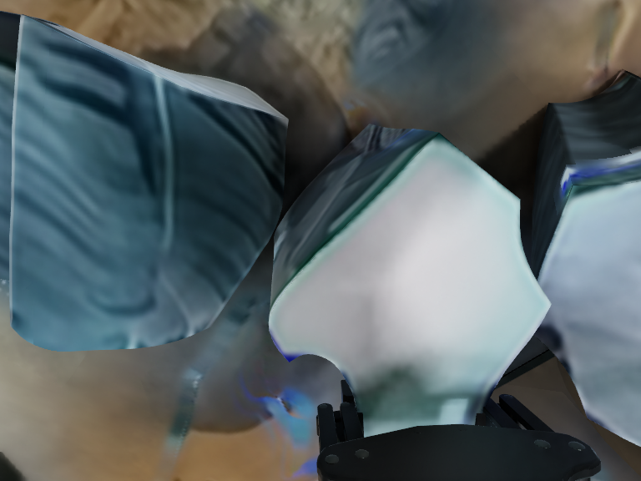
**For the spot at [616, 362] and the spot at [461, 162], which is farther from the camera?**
The spot at [616, 362]

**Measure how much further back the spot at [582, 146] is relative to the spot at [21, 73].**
Approximately 5.3 cm

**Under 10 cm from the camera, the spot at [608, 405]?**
No

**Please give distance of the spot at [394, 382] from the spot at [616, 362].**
Approximately 9.9 cm

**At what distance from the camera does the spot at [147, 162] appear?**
Approximately 13.3 cm

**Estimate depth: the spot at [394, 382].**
Approximately 14.9 cm

